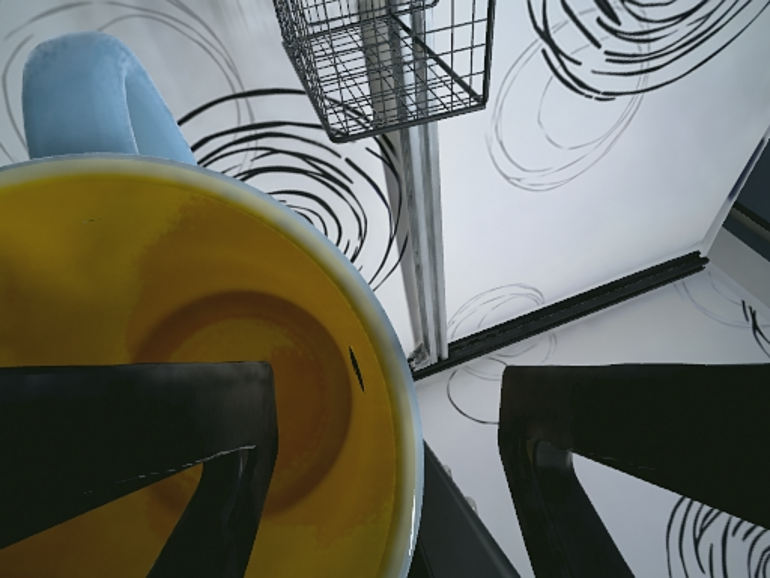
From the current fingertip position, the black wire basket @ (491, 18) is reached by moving 49 mm right, 117 mm up and 163 mm forward.
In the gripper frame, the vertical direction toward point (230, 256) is up.
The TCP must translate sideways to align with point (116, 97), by 48 mm left.
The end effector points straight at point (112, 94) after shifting 48 mm left and 54 mm up.
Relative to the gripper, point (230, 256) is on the left.
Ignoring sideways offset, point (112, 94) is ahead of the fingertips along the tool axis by 12 mm.
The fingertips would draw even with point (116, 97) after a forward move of 13 mm.
